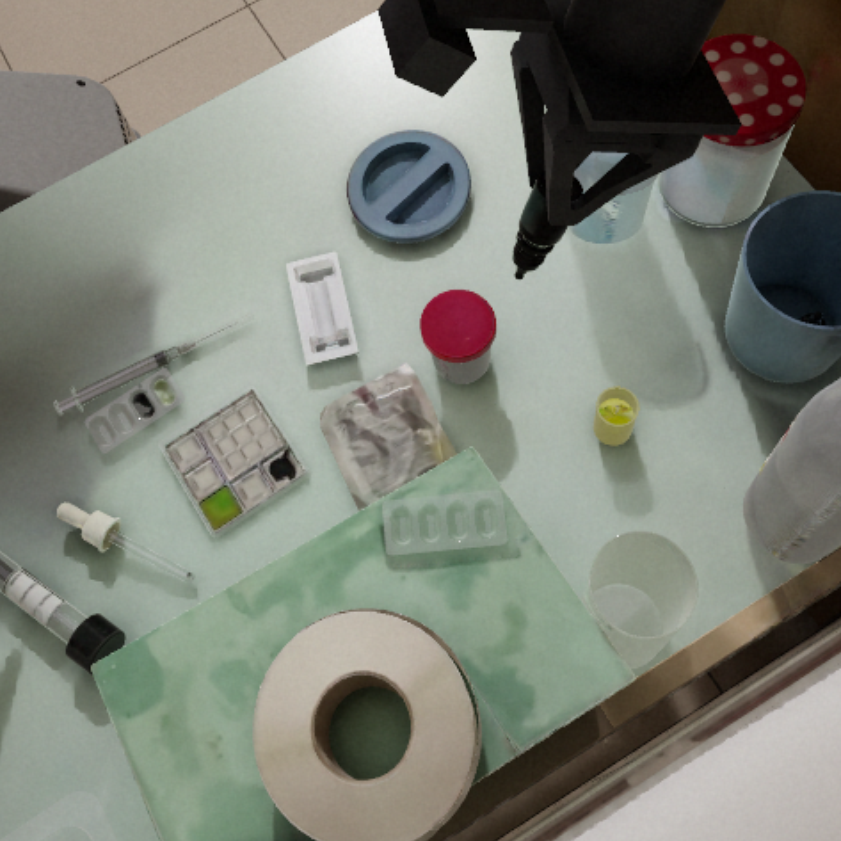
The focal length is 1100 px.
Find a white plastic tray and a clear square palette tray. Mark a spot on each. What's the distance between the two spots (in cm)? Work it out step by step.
White plastic tray: at (328, 306), depth: about 77.1 cm
Clear square palette tray: at (224, 461), depth: about 73.6 cm
Offset in the image plane: about 12.3 cm
Depth offset = 77.1 - 73.6 = 3.5 cm
Straight-line distance = sqrt(offset in the image plane^2 + depth offset^2) = sqrt(12.3^2 + 3.5^2) = 12.8 cm
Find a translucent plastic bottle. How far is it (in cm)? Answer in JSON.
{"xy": [800, 516], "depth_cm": 57.5}
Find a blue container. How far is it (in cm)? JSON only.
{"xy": [838, 272], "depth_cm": 69.7}
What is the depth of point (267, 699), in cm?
50.9
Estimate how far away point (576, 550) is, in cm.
68.5
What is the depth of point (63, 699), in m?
0.683
